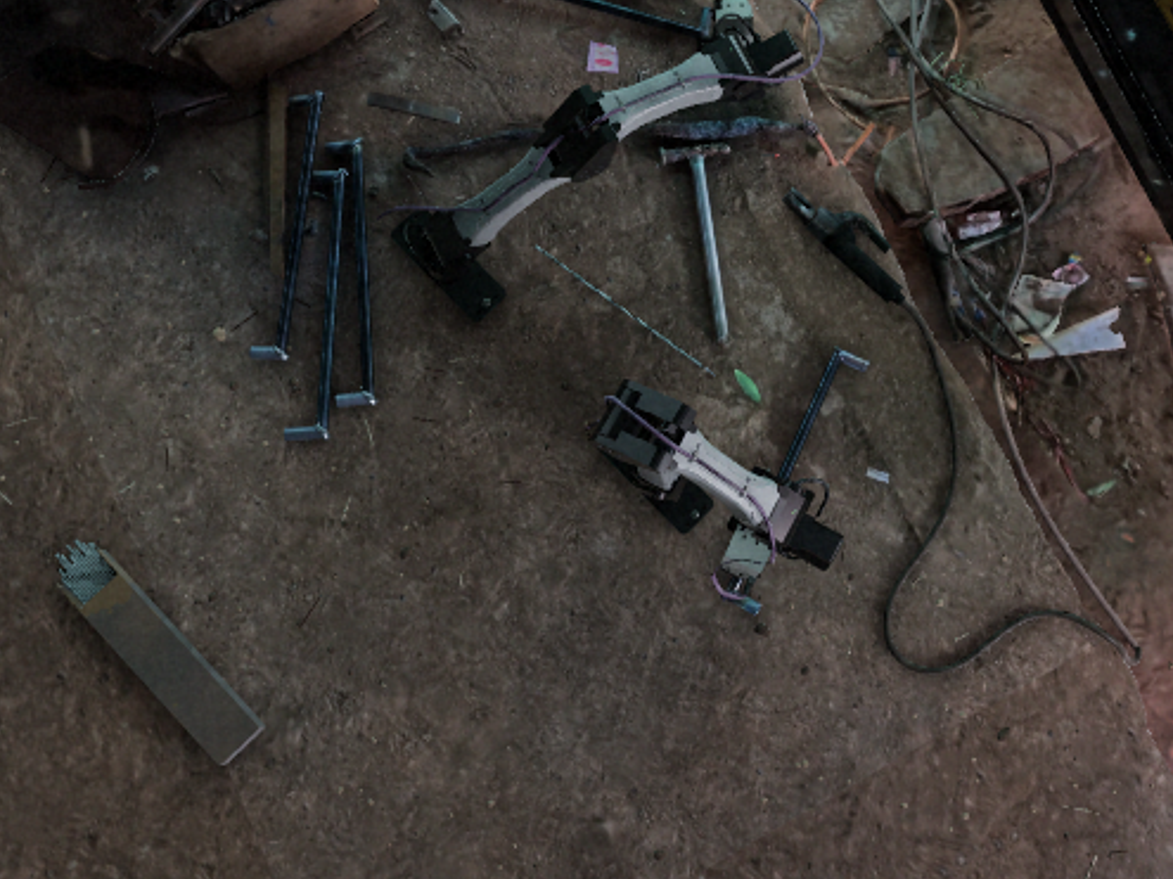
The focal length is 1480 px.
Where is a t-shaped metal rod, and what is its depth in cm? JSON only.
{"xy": [709, 259], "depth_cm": 234.0}
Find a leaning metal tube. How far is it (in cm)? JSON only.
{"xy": [157, 41], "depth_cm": 220.6}
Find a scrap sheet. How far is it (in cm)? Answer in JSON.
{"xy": [53, 93], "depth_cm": 233.0}
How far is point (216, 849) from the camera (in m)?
2.074
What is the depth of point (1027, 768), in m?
2.198
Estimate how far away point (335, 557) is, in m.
2.194
